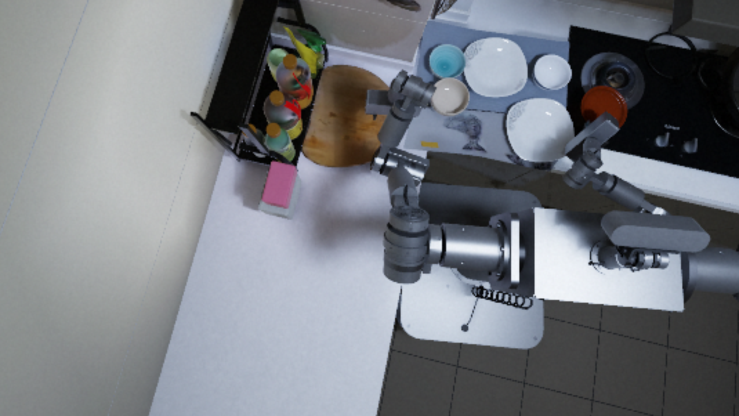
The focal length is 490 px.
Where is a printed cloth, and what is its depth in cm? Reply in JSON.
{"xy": [464, 137], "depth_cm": 162.4}
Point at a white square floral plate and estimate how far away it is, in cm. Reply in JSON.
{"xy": [506, 76], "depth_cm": 166.1}
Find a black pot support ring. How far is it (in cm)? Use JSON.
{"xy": [648, 47], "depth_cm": 162.7}
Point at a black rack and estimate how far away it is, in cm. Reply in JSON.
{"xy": [232, 82], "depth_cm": 125.4}
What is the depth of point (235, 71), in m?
1.26
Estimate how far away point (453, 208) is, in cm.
197.0
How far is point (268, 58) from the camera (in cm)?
152.5
